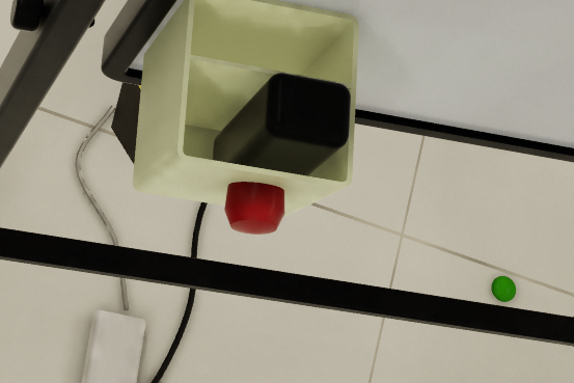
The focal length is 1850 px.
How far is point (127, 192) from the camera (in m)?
2.035
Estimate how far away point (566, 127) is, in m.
1.190
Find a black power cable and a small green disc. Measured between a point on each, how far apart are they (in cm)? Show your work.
Black power cable: pixel (191, 302), depth ≈ 201.0 cm
Small green disc: pixel (502, 288), depth ≈ 213.0 cm
Difference across the image ≈ 35.6 cm
Depth difference = 213.0 - 201.0 = 12.0 cm
Straight-line distance = √(difference across the image² + depth difference²) = √(35.6² + 12.0²) = 37.6 cm
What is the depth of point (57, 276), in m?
1.981
